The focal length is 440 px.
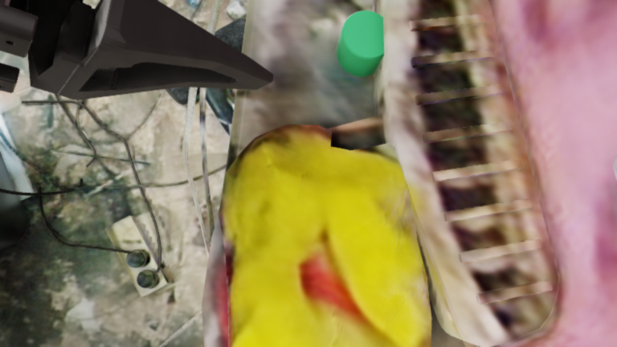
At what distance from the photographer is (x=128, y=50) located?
130 mm

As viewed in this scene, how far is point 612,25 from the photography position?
17.4 centimetres

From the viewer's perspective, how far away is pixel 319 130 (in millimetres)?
219

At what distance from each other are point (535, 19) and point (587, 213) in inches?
3.76

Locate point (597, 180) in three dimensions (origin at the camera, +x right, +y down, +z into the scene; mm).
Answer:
(125, 3, 192)

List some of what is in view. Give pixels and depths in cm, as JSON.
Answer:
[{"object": "cream power strip", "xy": [128, 230], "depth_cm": 88.0}, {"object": "hose", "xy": [190, 115], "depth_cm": 71.0}, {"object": "green cylinder", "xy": [358, 51], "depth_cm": 23.6}]

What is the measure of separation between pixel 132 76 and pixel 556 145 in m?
0.195

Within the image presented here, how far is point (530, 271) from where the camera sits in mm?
218

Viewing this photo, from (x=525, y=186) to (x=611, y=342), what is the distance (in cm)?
8.1

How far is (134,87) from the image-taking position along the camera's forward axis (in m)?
0.176

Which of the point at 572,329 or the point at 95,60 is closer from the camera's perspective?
the point at 95,60

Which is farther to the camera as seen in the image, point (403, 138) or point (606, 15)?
point (403, 138)

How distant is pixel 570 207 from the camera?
8.28 inches

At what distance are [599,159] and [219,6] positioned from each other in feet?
1.777

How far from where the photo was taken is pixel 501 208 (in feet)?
0.720

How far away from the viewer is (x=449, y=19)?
236 mm

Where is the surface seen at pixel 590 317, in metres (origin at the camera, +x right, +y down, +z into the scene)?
(0.121, 0.062, 0.190)

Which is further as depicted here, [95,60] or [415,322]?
[415,322]
